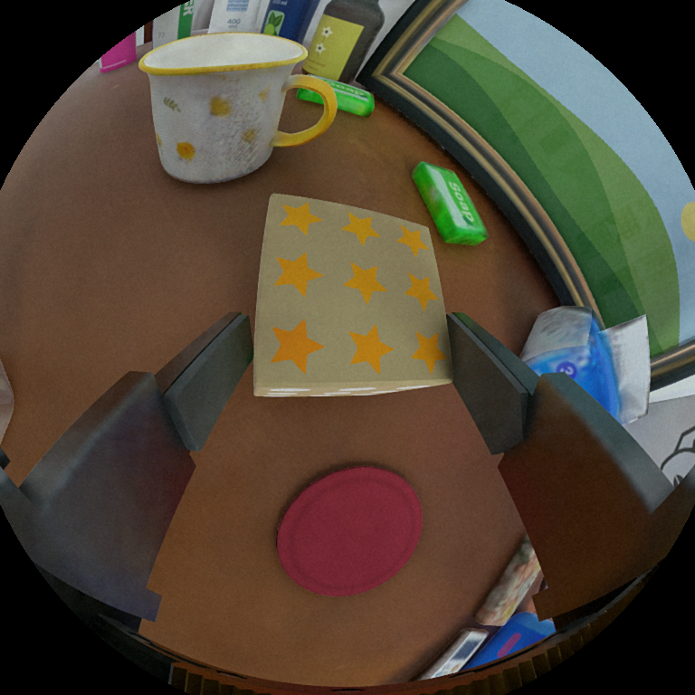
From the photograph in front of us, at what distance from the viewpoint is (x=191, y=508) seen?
0.10 metres

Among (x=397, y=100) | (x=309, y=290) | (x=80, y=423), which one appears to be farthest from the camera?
(x=397, y=100)

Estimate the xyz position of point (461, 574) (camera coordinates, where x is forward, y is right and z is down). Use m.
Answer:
(0.140, 0.091, 0.181)

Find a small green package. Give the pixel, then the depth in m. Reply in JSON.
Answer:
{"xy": [448, 199], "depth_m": 0.185}

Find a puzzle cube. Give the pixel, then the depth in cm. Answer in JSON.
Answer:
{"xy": [327, 284], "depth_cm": 6.1}

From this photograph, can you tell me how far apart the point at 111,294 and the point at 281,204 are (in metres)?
0.12

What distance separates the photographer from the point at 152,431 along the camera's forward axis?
3.4 cm

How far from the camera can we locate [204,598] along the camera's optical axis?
3.29 inches

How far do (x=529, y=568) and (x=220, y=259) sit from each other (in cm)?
36.2

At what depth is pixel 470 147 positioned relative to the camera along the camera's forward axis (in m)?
0.22

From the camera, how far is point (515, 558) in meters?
0.15

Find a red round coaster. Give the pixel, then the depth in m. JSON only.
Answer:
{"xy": [339, 542], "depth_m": 0.118}

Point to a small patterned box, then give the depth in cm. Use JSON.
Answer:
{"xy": [530, 567], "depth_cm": 14.5}

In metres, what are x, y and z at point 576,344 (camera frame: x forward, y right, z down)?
(0.146, 0.174, -0.002)

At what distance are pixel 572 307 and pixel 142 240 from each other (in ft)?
1.14

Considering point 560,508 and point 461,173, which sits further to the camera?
point 461,173

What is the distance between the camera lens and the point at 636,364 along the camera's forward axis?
0.12m

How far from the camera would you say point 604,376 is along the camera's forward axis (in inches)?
5.29

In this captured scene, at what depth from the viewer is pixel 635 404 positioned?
12.8cm

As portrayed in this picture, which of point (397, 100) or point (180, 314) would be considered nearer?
point (180, 314)

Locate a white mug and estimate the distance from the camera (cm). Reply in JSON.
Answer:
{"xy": [234, 108], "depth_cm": 8.7}

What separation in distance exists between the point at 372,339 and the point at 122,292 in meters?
0.14
